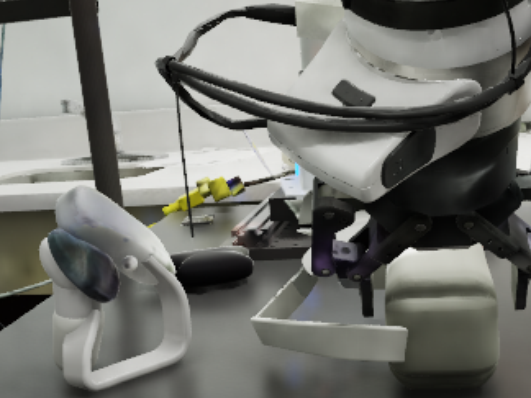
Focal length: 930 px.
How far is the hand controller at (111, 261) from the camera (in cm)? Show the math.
Real size ≈ 12.9 cm
Endpoints: (102, 193), (127, 379)
Size in pixels = √((127 - 102)² + (379 - 193)²) = 188 px
Depth = focal length × real size / size in pixels = 930 × 12.9 / 188 = 63.8 cm
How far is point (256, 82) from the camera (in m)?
2.11
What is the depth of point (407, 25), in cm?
37.2
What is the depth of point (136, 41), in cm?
215.1
